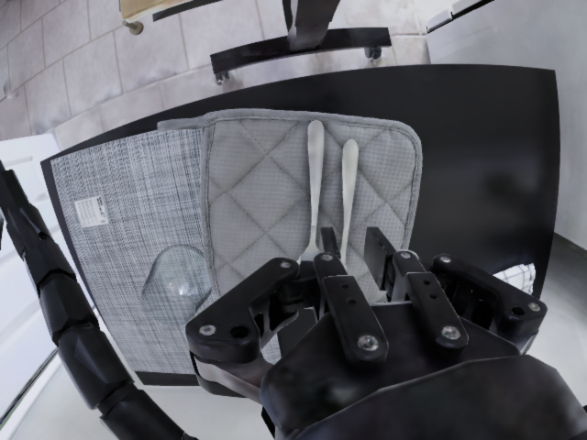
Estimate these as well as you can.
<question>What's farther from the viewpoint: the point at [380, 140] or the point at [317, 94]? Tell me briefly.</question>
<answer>Probably the point at [317, 94].</answer>
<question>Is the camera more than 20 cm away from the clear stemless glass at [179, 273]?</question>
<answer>yes</answer>
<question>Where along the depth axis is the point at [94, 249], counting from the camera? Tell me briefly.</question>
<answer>40.6 cm from the camera.</answer>
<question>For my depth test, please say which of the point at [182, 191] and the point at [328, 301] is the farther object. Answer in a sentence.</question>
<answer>The point at [182, 191] lies farther out.</answer>
